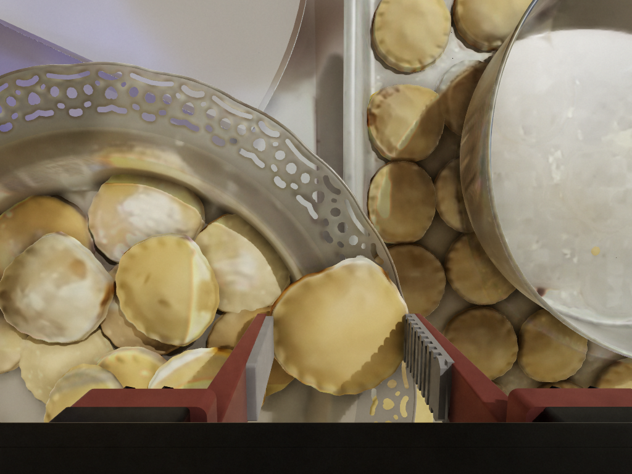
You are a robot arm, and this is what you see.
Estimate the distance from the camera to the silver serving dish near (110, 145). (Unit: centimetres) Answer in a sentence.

The silver serving dish near (110, 145) is at a depth of 15.2 centimetres.

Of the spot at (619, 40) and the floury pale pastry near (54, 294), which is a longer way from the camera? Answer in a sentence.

Between the spot at (619, 40) and the floury pale pastry near (54, 294), the greater distance from the camera belongs to the spot at (619, 40).

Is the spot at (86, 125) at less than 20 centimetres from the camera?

yes

